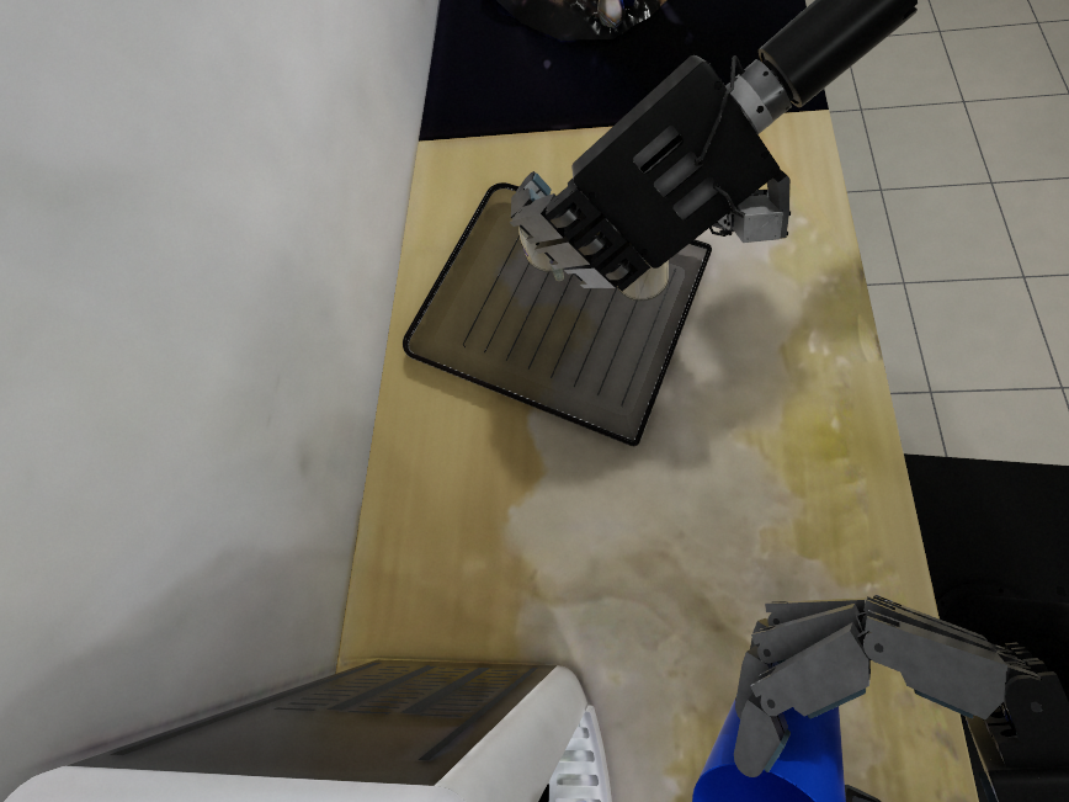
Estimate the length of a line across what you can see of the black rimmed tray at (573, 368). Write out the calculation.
Physical size ≈ 31.7 cm
Opposite edges: (447, 261), (675, 347)
Size in the image = √((675 − 447)² + (347 − 261)²) = 244 px
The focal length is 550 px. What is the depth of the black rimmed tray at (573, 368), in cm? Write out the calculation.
Depth = focal length × physical size ÷ size in the image = 550 × 31.7 ÷ 244 = 71.5 cm
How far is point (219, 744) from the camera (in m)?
0.307
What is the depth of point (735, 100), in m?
0.383
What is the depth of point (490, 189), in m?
0.755
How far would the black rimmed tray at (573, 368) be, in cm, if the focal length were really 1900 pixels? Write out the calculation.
Depth = focal length × physical size ÷ size in the image = 1900 × 31.7 ÷ 244 = 246.8 cm
